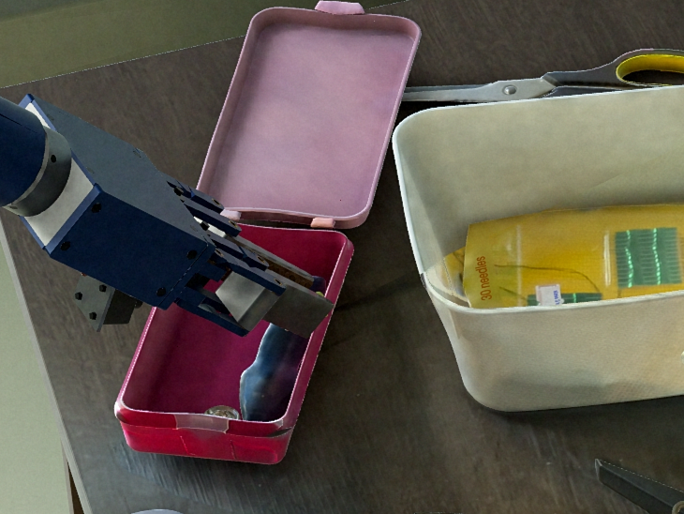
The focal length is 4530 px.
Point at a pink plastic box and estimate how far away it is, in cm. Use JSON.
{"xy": [266, 148], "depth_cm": 236.5}
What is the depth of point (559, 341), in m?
2.165
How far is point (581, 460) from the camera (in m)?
2.191
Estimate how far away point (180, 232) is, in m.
2.084
